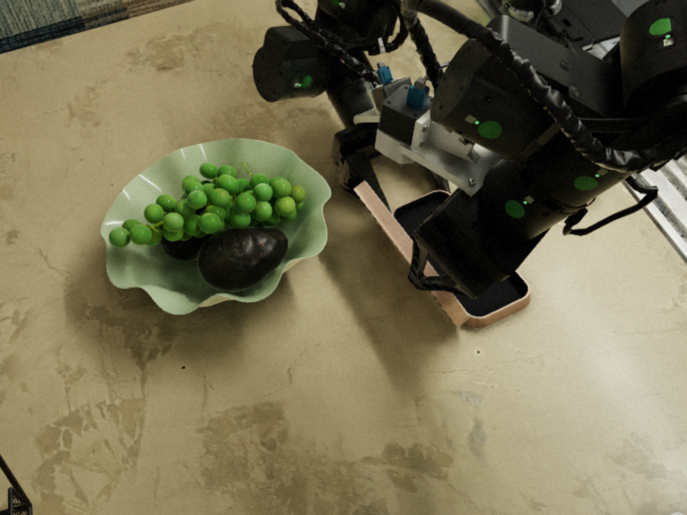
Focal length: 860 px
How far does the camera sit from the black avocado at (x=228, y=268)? About 80.3 cm.
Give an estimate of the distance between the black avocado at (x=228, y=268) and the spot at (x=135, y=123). About 33.0 cm.
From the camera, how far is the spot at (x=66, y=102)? About 108.4 cm.
